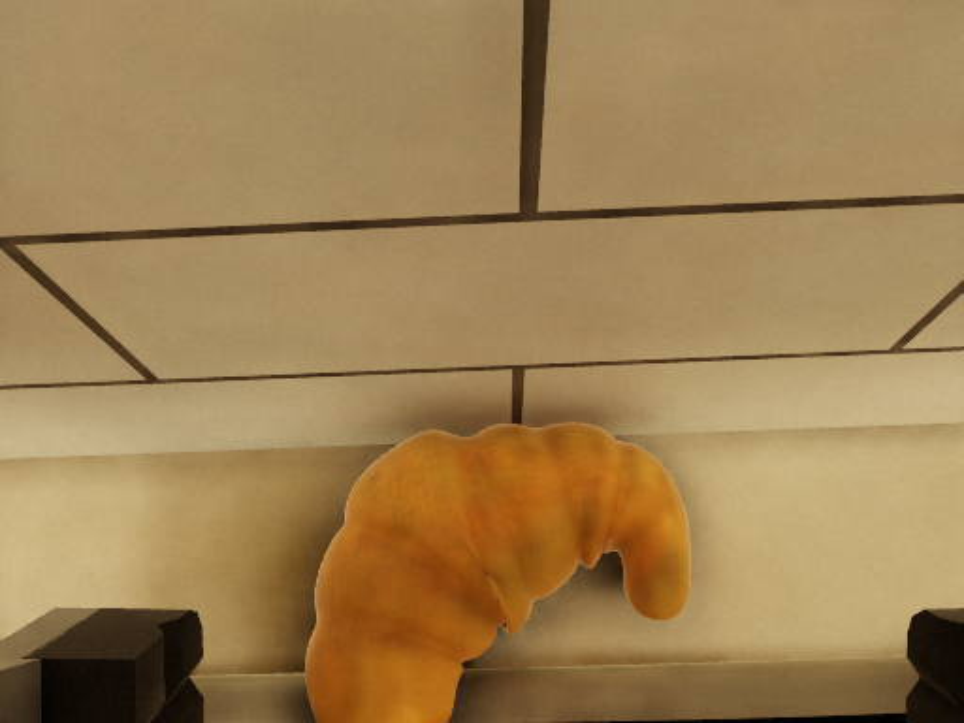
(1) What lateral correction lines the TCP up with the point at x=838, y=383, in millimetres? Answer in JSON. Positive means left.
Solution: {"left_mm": -45}
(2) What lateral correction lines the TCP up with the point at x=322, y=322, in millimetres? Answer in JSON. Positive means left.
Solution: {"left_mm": 27}
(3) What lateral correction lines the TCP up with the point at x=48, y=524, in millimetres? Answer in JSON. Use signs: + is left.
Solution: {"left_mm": 83}
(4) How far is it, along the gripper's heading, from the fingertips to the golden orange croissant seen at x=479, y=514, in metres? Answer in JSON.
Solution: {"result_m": 0.025}
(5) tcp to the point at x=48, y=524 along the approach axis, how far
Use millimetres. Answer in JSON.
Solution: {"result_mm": 50}
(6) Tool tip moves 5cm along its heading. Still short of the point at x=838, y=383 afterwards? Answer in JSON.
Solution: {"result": false}
